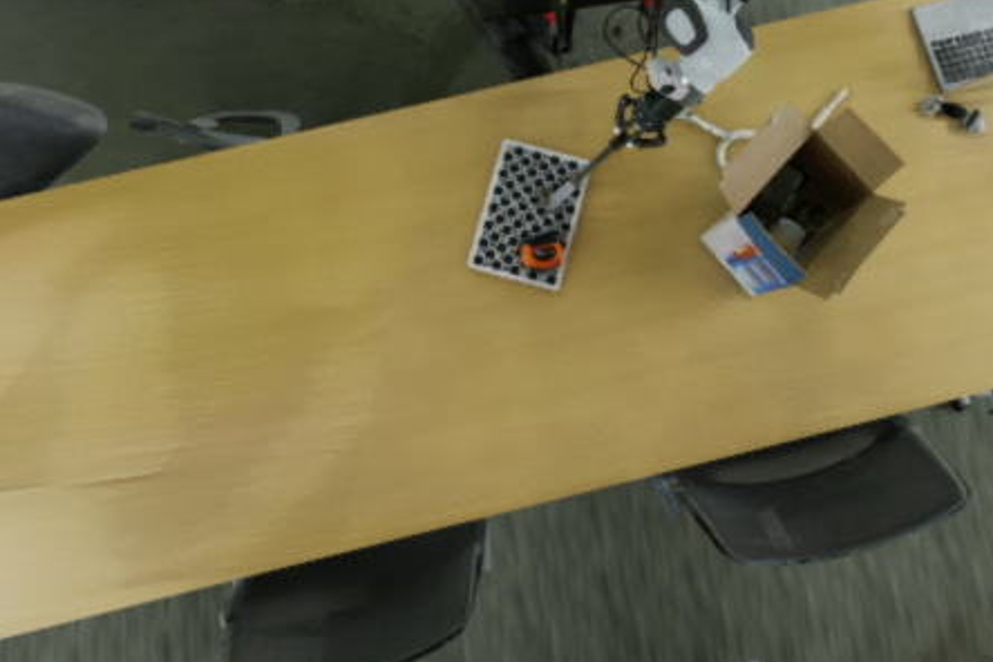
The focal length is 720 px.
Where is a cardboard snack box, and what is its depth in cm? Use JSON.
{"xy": [855, 220], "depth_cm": 133.6}
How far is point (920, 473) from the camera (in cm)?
139.1
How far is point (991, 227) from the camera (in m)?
1.588
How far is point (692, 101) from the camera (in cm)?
139.1
